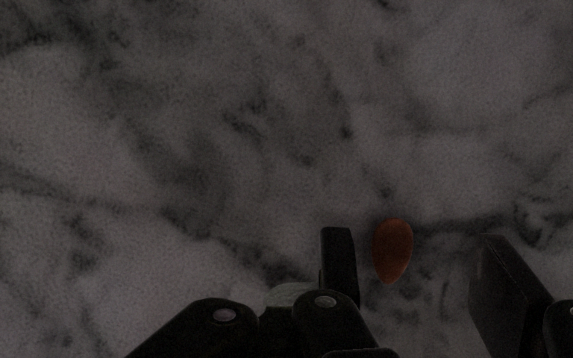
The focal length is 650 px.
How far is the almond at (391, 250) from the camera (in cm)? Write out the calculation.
Actual span ≈ 1.1 cm
Endpoints: (370, 250), (412, 250)
Span in pixels = 412 - 370 = 42 px
Distance = focal length · actual span / span in pixels = 650 · 1.1 / 42 = 17.0 cm
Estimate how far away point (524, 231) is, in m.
0.180
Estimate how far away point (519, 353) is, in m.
0.131
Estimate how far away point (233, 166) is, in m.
0.175
